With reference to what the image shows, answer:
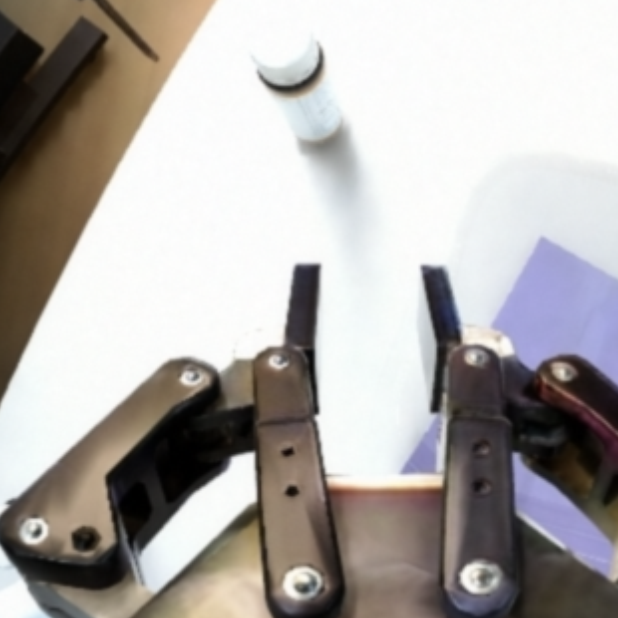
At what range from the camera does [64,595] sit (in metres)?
0.10

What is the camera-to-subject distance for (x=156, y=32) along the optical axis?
3.553 ft

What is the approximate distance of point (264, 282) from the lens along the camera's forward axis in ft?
0.87

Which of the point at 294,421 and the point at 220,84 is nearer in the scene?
the point at 294,421

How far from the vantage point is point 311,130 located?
24.5cm

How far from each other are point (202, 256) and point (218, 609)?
19.2 cm

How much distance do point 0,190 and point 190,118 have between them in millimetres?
1006

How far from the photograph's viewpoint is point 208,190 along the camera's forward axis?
10.70 inches

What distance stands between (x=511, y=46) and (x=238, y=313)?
0.16 metres

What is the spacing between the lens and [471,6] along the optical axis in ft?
0.84

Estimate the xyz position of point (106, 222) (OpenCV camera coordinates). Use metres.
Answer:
(-0.090, -0.036, 0.279)

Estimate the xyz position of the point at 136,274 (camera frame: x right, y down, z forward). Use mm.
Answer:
(-75, -14, 276)

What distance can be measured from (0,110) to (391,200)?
3.418 feet

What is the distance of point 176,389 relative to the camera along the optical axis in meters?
0.13

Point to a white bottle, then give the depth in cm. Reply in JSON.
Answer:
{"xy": [319, 98], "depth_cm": 21.8}

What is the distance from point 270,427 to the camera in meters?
0.12
